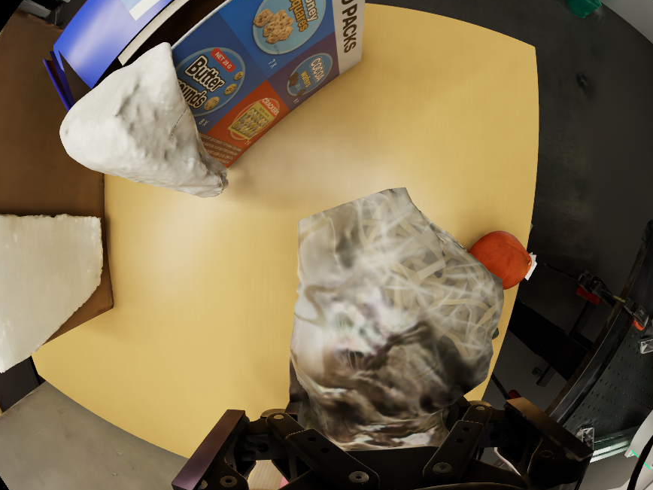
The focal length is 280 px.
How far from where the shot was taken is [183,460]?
1.565 feet

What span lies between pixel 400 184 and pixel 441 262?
264 millimetres

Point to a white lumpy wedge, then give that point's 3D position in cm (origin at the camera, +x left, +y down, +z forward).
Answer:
[140, 127], at (11.4, -7.2, 13.7)

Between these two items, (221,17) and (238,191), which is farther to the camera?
(238,191)

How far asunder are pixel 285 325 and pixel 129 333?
1.072 ft

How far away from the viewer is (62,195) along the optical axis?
29.6 centimetres

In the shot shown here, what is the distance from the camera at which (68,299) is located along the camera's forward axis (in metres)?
0.30

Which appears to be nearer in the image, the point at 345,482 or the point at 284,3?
the point at 345,482

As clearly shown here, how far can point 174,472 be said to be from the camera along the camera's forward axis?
1.424ft

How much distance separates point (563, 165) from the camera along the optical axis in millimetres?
961

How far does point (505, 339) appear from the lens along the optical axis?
1.12m

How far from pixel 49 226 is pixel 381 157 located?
475mm

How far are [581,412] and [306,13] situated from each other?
25.73 inches

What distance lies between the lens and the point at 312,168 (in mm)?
355

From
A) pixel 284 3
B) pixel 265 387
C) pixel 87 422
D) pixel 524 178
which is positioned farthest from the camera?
pixel 87 422

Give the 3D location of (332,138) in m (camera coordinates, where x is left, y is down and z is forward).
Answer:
(-0.007, -0.136, 0.346)

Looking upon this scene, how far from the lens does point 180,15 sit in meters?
0.22

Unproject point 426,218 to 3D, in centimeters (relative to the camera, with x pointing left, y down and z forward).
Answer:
(-3.9, -1.1, 10.7)
